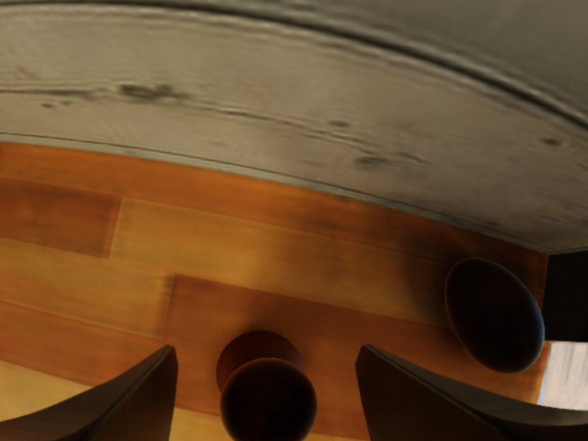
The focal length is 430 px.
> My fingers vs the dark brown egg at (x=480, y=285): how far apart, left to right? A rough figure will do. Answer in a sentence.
I need to move sideways to line up with the dark brown egg at (x=480, y=285), and the move is 4 in to the right.
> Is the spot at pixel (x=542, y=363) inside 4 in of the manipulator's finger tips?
nope
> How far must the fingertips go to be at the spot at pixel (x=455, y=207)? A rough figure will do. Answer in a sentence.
From the fingertips, the distance to the spot at pixel (x=455, y=207) comes to 4 in.
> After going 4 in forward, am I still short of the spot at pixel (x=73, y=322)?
nope
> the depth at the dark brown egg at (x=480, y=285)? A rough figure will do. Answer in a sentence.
The camera sees the dark brown egg at (x=480, y=285) at a depth of 6 in.
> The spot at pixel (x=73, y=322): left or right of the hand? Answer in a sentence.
Relative to the end effector, the spot at pixel (x=73, y=322) falls on the left.
